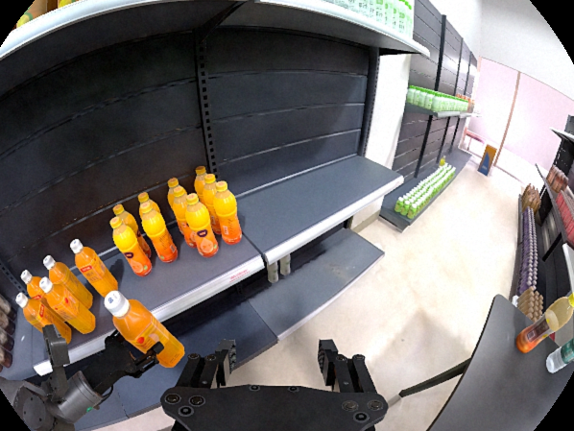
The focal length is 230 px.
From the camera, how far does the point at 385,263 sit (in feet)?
4.989

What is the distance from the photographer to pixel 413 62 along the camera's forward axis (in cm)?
125.5

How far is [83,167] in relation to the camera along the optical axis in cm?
45.6

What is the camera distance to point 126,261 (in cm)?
62.7

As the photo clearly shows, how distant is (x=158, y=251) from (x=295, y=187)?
599 mm

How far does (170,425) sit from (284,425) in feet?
4.063

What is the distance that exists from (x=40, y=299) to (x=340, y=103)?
138.7cm

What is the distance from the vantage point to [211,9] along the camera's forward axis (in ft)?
1.015

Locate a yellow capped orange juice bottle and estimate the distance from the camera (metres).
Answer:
(123, 242), 0.486 metres

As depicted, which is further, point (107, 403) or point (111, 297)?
point (107, 403)

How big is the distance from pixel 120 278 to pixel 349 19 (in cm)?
97.8

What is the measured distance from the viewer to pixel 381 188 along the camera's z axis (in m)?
0.986

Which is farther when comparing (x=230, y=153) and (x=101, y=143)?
(x=230, y=153)

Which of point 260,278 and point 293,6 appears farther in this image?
point 260,278

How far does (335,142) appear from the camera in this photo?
3.594 ft

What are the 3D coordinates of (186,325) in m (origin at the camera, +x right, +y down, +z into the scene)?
(-0.525, 0.580, 1.015)

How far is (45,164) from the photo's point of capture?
36.1 cm

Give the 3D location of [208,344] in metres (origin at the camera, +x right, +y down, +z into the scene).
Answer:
(-0.383, 0.634, 0.950)

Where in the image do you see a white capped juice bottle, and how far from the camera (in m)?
[139,319], 0.255 m
